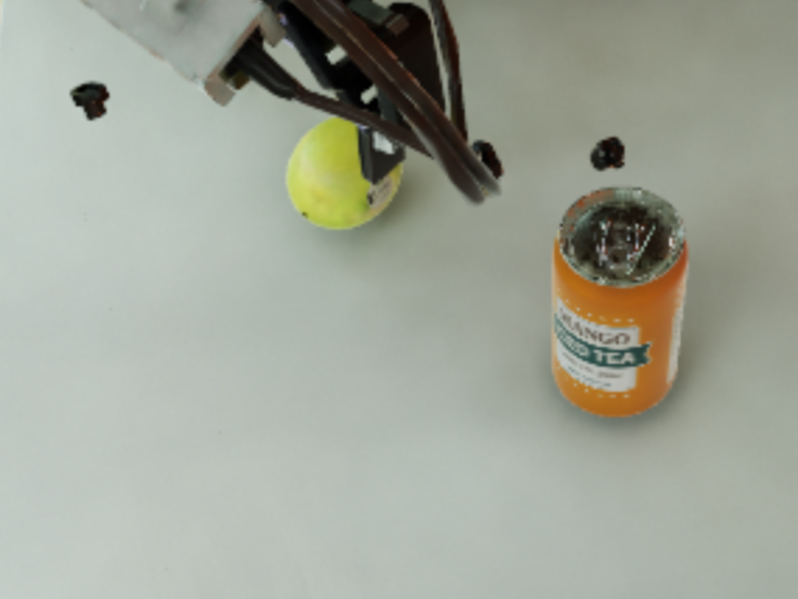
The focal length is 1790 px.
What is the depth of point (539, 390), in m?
0.838
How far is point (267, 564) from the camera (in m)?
0.808
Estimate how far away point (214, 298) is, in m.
0.894
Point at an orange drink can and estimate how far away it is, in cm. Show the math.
Location: (623, 359)
Opposite edges: (551, 302), (683, 302)
Apparent span = 683 − 551 = 132 px
Real span ≈ 5.5 cm
Distance = focal length × real span / apparent span = 1790 × 5.5 / 132 = 74.6 cm
